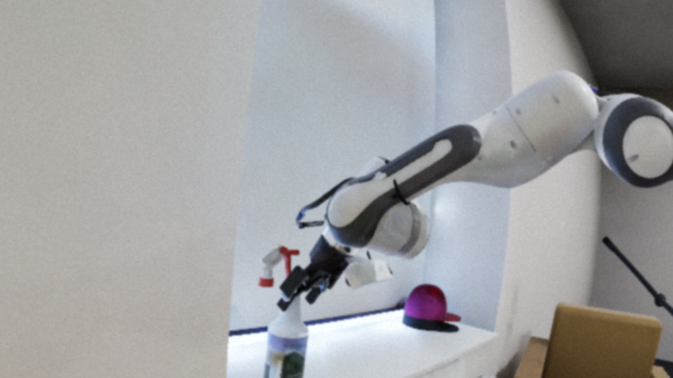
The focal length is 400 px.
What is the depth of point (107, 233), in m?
0.50
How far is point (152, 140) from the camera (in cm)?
52.4
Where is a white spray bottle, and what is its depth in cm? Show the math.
Pixel: (277, 353)
Edge pixels: (266, 345), (307, 349)
Span in pixels = sqrt((307 - 266)**2 + (349 - 345)**2) = 41 px
Real span ~ 8.3 cm
Depth = focal length * real span / span in pixels = 400 * 8.3 / 41 = 81.0 cm
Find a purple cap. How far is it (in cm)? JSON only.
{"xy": [421, 299], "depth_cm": 140.7}
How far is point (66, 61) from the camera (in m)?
0.43
